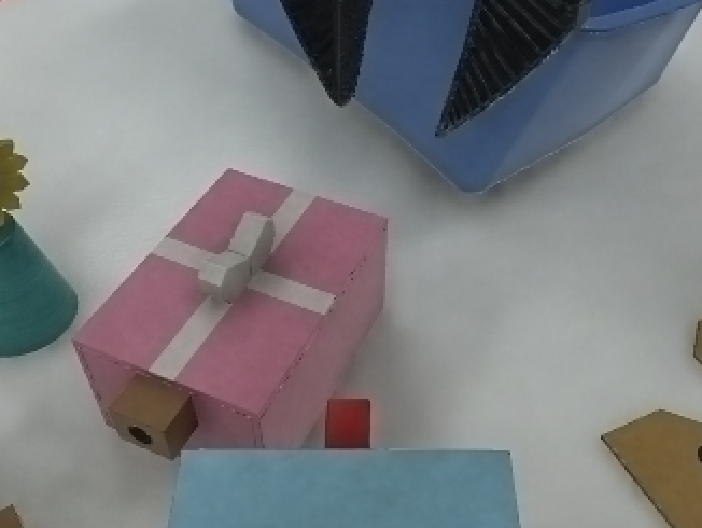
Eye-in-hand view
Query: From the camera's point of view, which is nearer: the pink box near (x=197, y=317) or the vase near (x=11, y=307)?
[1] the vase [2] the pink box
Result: 2
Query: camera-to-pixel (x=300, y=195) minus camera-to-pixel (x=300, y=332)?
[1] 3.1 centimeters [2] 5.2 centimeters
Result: 2
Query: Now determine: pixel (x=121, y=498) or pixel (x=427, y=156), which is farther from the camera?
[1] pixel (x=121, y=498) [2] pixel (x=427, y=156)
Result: 2
